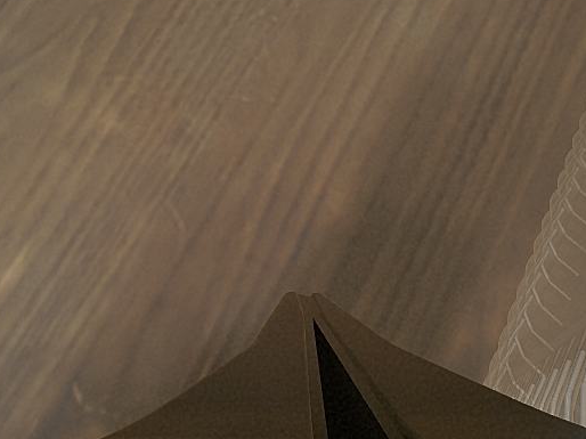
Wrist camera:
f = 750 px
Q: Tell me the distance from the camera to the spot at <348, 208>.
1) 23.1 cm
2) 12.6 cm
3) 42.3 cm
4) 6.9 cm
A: 1
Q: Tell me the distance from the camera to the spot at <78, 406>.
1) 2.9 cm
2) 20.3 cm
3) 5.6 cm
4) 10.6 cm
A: 2
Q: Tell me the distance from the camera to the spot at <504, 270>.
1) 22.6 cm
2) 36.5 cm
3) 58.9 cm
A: 1
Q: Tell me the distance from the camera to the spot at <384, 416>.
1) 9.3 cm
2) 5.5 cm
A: 2
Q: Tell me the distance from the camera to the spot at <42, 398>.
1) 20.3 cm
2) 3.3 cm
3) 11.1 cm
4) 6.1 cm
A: 1
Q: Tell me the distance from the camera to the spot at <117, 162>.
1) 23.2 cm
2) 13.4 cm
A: 1
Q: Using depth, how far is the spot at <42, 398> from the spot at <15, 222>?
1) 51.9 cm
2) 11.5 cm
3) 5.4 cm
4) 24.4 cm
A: 3
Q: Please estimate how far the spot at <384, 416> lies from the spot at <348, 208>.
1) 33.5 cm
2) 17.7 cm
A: 2
